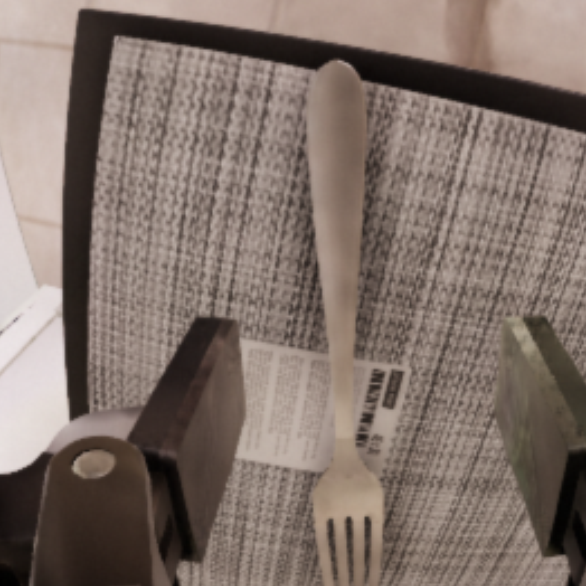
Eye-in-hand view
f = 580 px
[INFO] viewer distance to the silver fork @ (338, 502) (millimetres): 187
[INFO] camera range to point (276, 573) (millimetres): 210
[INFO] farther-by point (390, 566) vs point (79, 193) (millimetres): 49
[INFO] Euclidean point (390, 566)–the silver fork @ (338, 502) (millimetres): 44
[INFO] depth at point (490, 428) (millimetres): 173
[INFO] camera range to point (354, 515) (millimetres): 188
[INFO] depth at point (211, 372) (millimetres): 86
